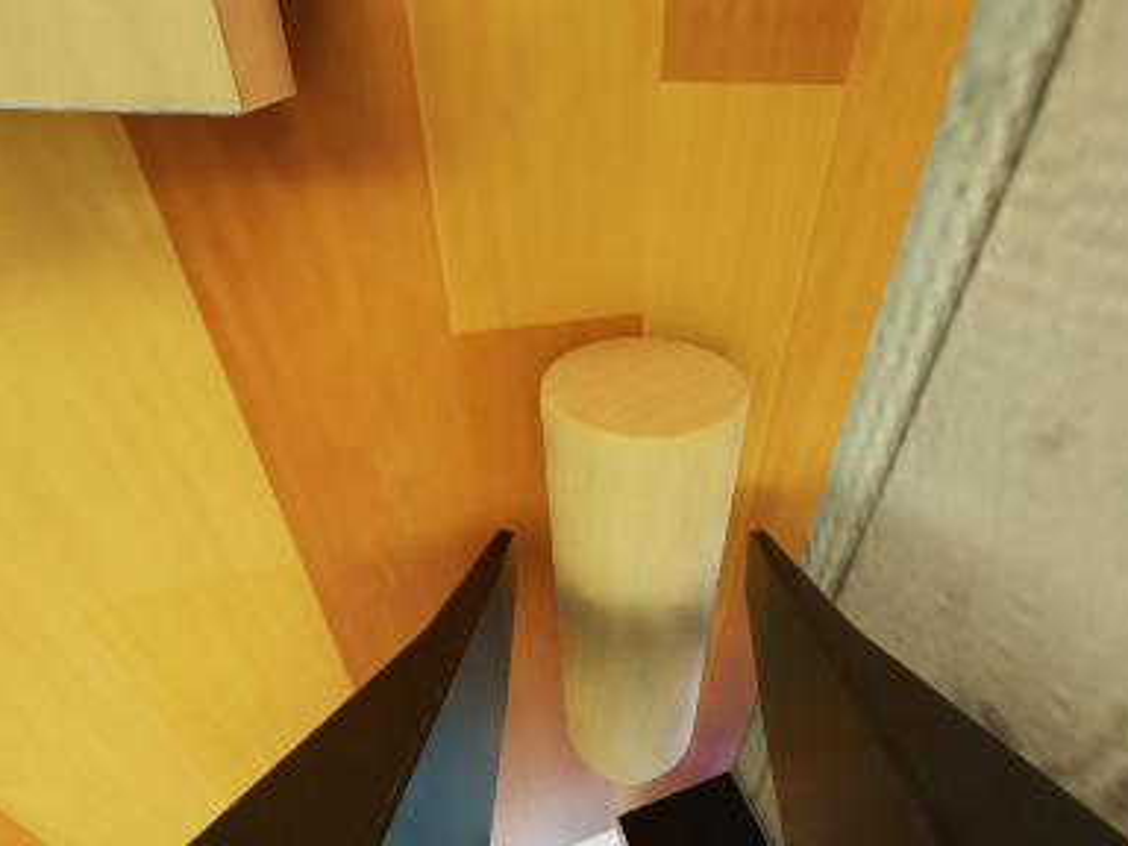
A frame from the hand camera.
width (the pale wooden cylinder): 0.03 m
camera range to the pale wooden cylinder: 0.08 m
